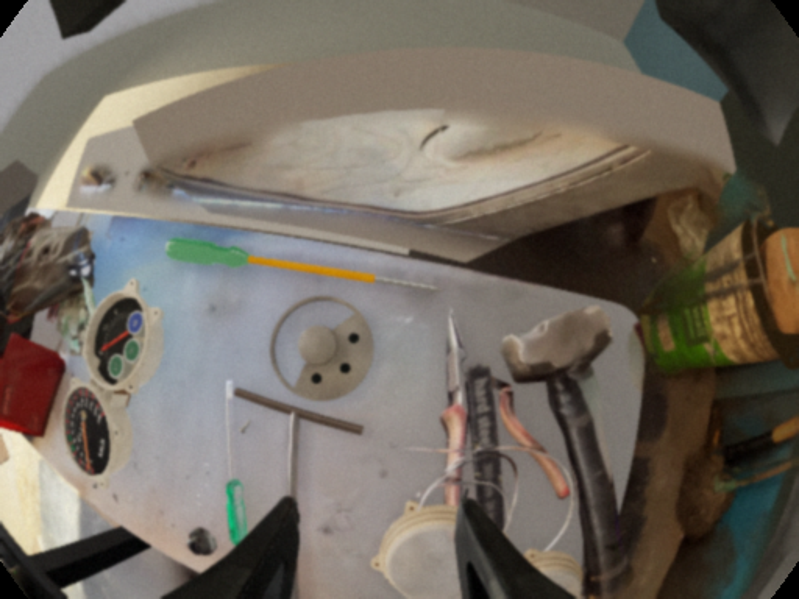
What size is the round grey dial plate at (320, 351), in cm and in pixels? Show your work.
Actual size ≈ 8.8 cm
Edges: (322, 296), (322, 400)
Size in the image = 400 - 296 = 104 px
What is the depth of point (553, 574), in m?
0.18
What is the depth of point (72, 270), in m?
0.24
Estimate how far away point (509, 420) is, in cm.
23.6
